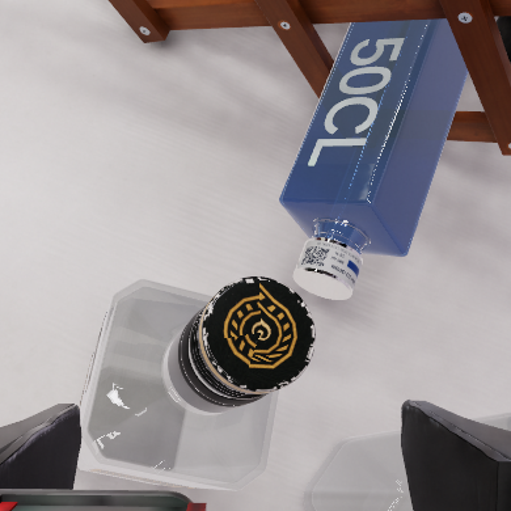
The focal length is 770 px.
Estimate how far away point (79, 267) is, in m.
0.460
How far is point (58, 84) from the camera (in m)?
0.483
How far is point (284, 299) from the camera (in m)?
0.185
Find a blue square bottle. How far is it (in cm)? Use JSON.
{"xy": [378, 87], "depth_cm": 42.5}
